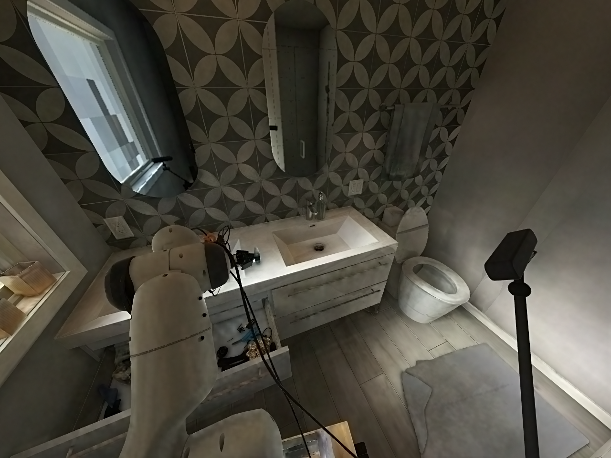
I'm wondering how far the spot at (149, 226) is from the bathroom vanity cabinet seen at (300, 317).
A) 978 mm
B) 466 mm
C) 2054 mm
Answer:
A
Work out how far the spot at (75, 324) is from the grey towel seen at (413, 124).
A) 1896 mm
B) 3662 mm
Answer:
A
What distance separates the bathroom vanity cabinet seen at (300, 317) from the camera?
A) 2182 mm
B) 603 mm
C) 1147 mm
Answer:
C
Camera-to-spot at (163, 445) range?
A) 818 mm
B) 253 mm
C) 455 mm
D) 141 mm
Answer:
B
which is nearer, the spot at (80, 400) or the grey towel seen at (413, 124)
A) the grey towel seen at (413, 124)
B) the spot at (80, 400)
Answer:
B
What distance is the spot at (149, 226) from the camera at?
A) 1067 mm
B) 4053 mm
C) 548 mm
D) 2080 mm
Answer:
A
